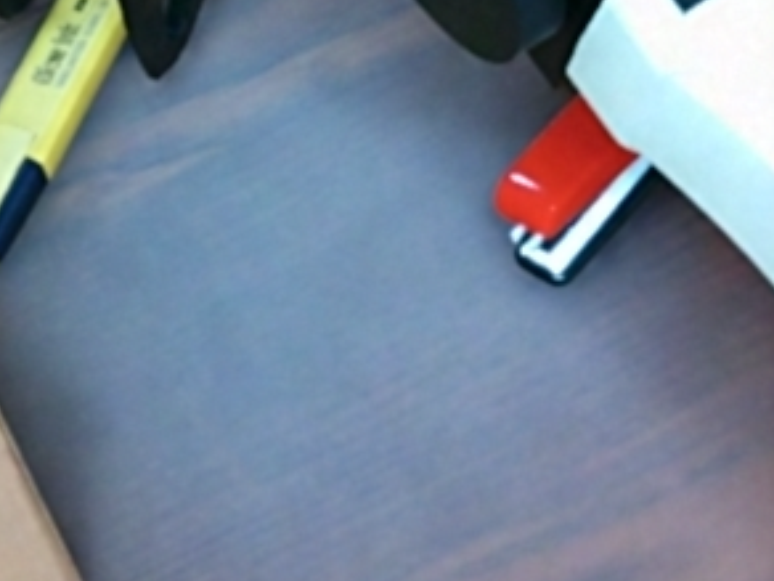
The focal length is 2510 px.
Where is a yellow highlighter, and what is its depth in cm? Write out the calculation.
Location: (62, 102)
Edge pixels: (33, 45), (100, 80)
Apparent size = √((100 − 33)² + (80 − 45)²) = 76 px
Actual size ≈ 2.3 cm
Depth = focal length × actual size ÷ apparent size = 2510 × 2.3 ÷ 76 = 76.0 cm
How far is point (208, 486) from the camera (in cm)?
68.1
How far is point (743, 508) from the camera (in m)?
0.642
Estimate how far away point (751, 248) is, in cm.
45.7
